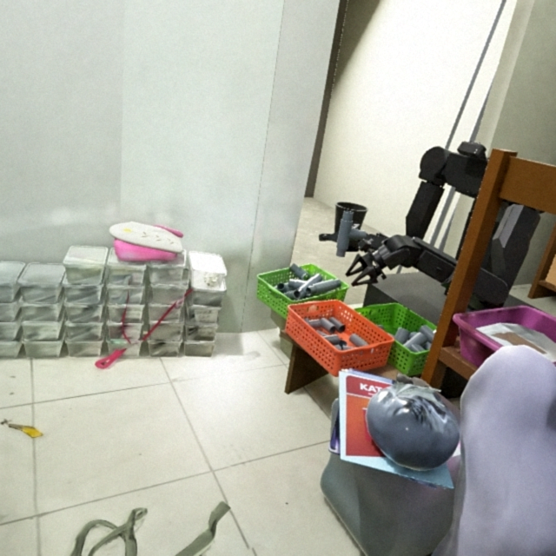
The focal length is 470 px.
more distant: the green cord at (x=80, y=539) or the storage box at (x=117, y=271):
the storage box
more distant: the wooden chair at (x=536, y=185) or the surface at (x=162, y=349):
the surface at (x=162, y=349)
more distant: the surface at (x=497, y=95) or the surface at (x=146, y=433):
the surface at (x=497, y=95)
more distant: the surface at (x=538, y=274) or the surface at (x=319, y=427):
the surface at (x=538, y=274)
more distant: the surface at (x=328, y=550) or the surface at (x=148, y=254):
the surface at (x=148, y=254)
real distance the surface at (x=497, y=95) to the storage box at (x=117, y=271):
6.6 ft
